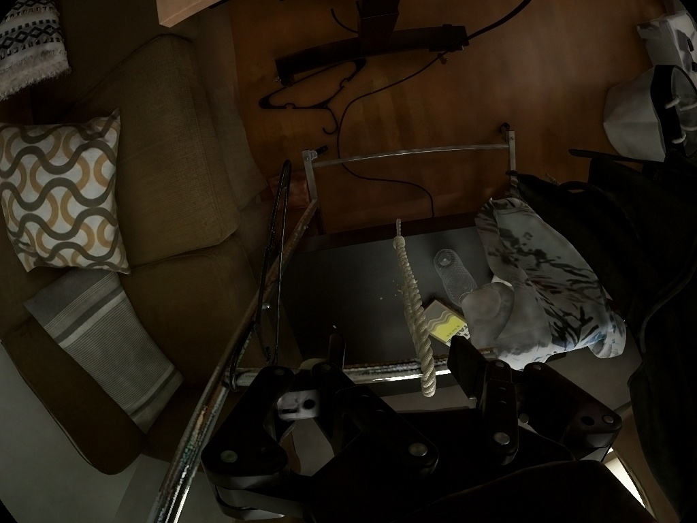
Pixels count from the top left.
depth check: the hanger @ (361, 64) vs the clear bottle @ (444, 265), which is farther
the hanger
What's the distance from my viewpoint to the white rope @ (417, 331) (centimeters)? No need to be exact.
~27 cm
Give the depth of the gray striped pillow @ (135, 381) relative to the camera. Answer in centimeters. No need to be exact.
~75 cm
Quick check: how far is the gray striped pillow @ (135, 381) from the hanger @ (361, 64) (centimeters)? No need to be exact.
~135 cm
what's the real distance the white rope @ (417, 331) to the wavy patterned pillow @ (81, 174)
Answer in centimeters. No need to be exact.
~77 cm
